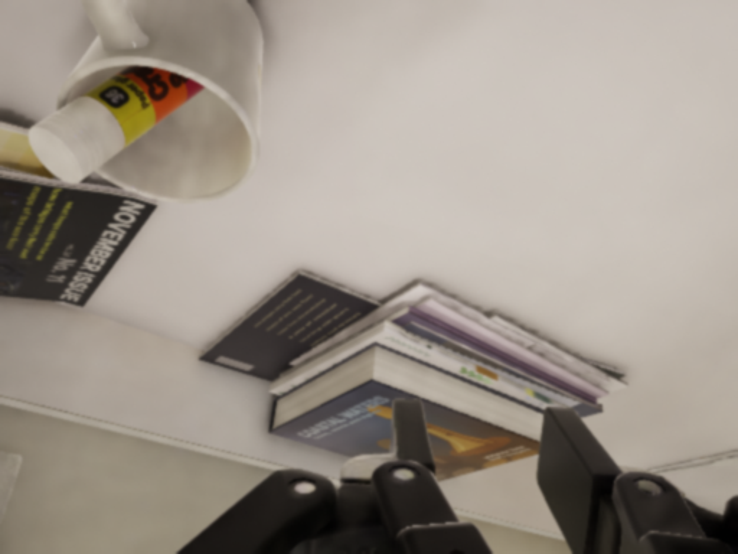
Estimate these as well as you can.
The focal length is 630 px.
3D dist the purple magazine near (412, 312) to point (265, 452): 256 mm
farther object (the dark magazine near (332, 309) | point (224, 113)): the dark magazine near (332, 309)
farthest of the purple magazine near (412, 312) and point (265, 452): point (265, 452)
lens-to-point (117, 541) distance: 577 mm
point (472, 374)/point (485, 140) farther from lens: point (472, 374)
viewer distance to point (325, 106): 400 mm
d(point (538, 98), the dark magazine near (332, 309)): 282 mm
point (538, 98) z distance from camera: 390 mm
